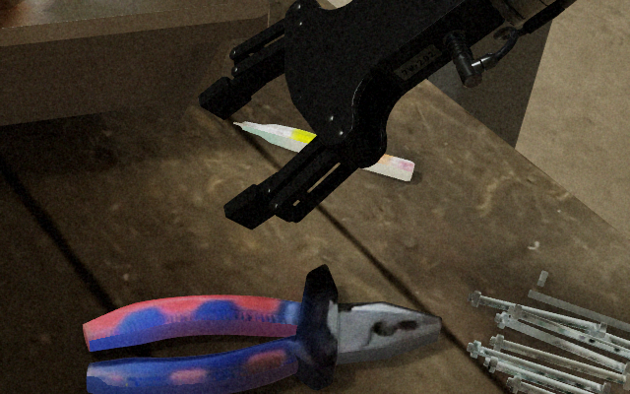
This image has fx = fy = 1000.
Give the depth of the gray bolt at (564, 306) relative to the camera. In inches, please.
23.9 inches
Guess how far the spot at pixel (159, 339) is from the lens. In inches, please.
22.2 inches
How far does the silver bolt at (619, 378) lie from the point of view of this shot, in inches?
22.5 inches
What depth does the camera see the spot at pixel (335, 127) at, in inches?
16.8 inches
What's the depth of the spot at pixel (262, 65) in this frame, in inches?
19.1 inches
